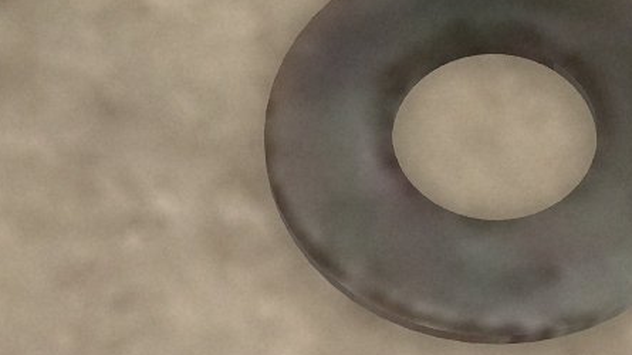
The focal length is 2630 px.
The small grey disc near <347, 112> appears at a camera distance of 12.7 inches.
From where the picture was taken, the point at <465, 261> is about 12.3 inches away.
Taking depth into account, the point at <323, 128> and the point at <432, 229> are 0.8 inches apart.
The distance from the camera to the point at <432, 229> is 12.4 inches.
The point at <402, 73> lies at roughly 12.8 inches from the camera.
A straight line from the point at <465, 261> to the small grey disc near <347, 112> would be 1.0 inches long.
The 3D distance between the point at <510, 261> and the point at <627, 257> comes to 0.5 inches.
